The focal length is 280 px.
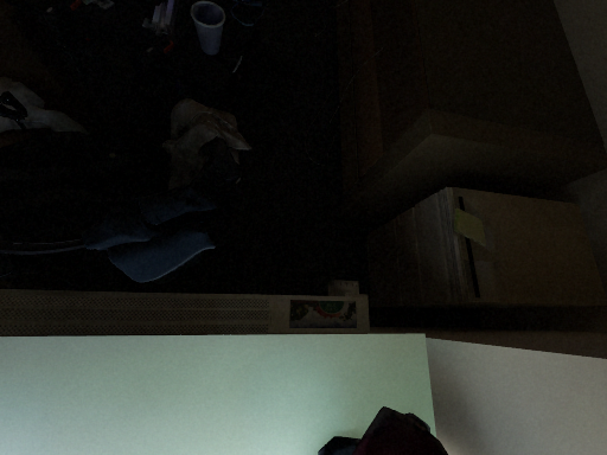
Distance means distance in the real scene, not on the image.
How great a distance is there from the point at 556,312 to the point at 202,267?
152.9cm

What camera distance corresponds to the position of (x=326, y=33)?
1978 mm

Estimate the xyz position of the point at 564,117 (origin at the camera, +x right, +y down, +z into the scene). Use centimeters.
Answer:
(96.0, -40.3, 103.8)

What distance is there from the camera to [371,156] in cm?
122.0

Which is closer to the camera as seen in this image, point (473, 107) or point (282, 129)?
point (473, 107)

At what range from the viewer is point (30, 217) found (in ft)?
2.542

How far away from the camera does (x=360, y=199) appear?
52.59 inches

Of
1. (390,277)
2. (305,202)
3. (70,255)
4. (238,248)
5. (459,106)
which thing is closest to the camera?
(70,255)

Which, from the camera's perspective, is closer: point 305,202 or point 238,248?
point 238,248

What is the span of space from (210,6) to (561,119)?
1238 mm

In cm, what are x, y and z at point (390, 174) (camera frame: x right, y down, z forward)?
(33.9, -20.5, 109.9)

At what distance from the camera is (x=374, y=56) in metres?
1.278

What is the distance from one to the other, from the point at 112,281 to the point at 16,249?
84.1 centimetres

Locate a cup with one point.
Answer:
[202,8]

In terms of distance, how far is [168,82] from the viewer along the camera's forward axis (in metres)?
0.861

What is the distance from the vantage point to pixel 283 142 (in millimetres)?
1638

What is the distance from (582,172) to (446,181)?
1.568 feet

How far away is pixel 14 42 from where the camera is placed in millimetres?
834
